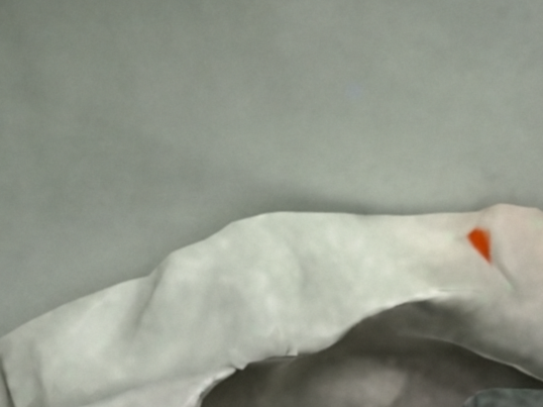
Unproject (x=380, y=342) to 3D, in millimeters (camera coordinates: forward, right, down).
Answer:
(383, 31, 39)

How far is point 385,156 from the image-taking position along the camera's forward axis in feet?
1.195

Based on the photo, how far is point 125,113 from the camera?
1.195 ft

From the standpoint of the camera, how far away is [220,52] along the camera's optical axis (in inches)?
13.87

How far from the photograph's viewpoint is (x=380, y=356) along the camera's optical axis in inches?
15.33

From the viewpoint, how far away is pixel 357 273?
35.4 centimetres

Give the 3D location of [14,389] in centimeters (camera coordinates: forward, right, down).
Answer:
(36.2, -6.6, 4.8)

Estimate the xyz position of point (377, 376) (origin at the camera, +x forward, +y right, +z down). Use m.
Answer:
(0.391, 0.030, 0.050)

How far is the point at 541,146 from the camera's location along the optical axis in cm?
35.8

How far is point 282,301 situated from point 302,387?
0.152ft

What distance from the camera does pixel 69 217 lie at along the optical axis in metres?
0.383

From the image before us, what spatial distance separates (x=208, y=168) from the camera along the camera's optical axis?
371 millimetres

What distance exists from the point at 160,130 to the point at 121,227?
33mm

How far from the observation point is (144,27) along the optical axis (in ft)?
1.150
